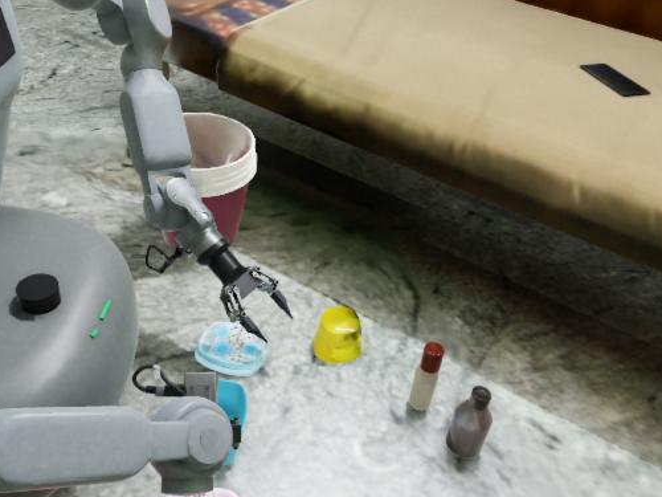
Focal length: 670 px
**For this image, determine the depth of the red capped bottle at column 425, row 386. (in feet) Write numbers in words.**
four feet

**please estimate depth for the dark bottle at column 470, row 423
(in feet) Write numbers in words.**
four feet

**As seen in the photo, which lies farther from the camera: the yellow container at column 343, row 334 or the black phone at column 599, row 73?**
the black phone

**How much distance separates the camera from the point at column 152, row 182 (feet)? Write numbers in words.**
four feet

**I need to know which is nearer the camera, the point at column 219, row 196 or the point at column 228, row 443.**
the point at column 228, row 443

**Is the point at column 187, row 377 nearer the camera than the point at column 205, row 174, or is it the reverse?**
the point at column 187, row 377

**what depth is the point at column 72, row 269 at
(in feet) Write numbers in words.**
four feet

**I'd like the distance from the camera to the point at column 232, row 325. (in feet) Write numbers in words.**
four feet

